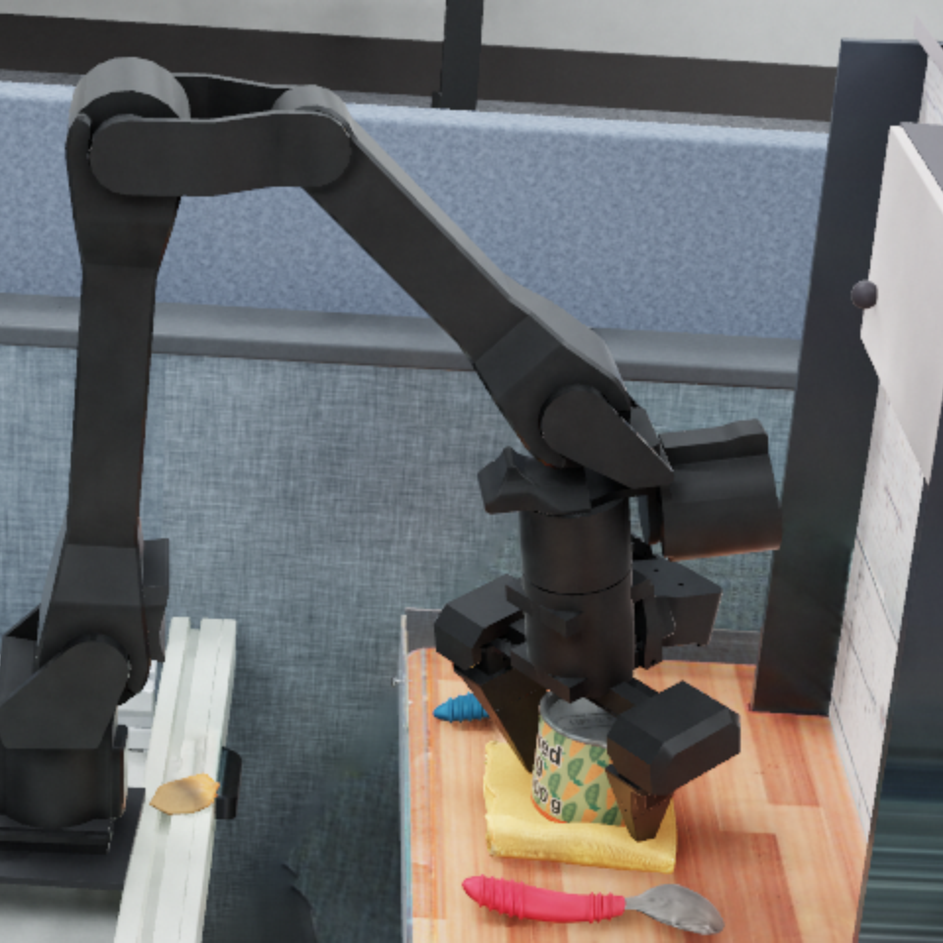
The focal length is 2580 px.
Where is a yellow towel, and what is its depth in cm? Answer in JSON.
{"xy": [519, 833], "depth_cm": 135.9}
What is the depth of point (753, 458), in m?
1.297
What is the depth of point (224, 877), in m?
1.678
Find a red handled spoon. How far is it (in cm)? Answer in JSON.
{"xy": [523, 900], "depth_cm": 131.2}
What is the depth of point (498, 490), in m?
1.282
